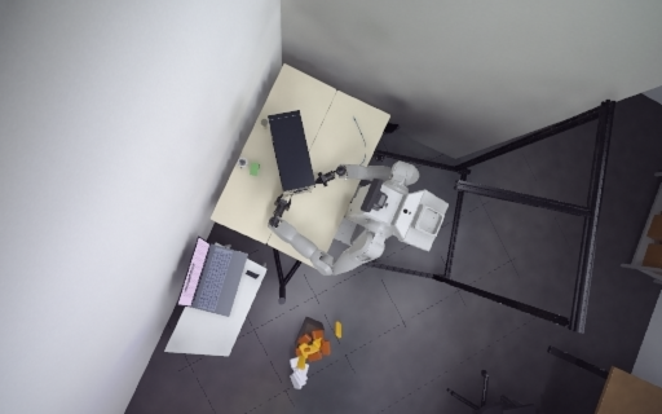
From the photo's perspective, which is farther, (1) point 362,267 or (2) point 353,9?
(1) point 362,267

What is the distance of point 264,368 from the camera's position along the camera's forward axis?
3197mm

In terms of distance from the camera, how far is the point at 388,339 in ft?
10.963

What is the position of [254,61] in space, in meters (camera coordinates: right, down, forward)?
(-0.444, -0.839, 2.122)

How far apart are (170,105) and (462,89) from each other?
1.700 m

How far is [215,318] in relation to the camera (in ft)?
8.430

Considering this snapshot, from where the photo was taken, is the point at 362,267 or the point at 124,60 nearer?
the point at 124,60

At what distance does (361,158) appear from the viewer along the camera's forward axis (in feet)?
8.407

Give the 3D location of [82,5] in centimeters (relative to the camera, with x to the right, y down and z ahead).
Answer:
(-49.3, -39.9, 72.9)

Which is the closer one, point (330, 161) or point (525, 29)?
point (525, 29)

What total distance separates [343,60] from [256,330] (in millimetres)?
2303

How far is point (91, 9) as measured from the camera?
2.482ft

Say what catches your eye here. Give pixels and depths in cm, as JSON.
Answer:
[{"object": "black computer tower", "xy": [298, 163], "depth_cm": 208.3}, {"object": "laptop", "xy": [207, 261], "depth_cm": 256.0}]

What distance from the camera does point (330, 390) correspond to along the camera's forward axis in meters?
3.261

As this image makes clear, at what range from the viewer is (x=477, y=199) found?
349.5 centimetres

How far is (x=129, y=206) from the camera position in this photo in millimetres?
1362

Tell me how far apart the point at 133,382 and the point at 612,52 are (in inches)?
142.23

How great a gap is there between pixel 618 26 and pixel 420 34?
0.826 metres
